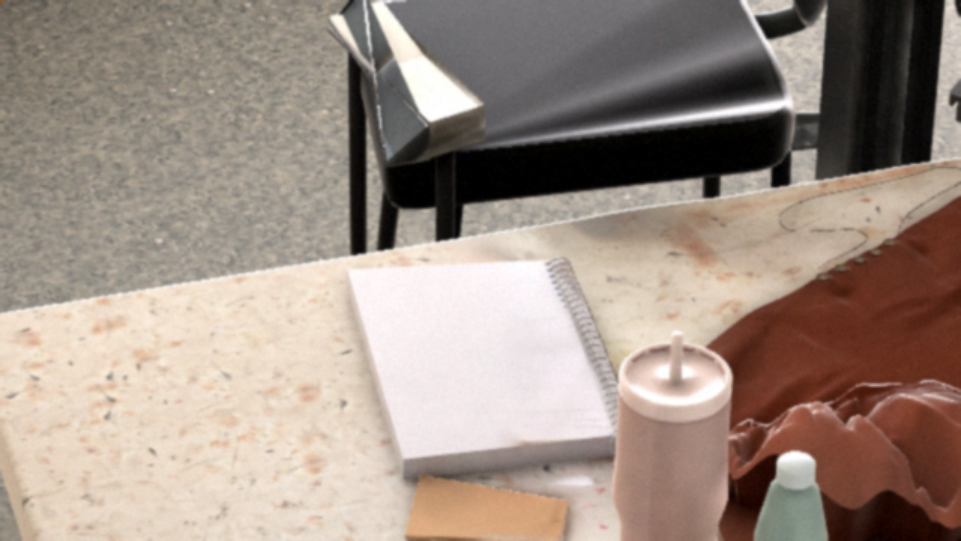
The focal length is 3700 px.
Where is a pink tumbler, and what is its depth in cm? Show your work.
Location: (665, 495)
Edges: (614, 466), (728, 469)
Size in pixels = √((728 - 614)² + (469 - 466)²) = 114 px
Real size ≈ 9.2 cm
Depth = focal length × real size / size in pixels = 3700 × 9.2 / 114 = 298.6 cm
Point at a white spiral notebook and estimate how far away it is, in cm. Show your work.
Location: (532, 359)
Edges: (372, 375), (605, 348)
Size in pixels = √((605 - 372)² + (375 - 348)²) = 235 px
Real size ≈ 21.4 cm
Depth = focal length × real size / size in pixels = 3700 × 21.4 / 235 = 336.9 cm
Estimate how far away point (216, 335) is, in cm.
340.7
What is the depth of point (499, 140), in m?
4.341
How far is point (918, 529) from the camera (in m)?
3.115
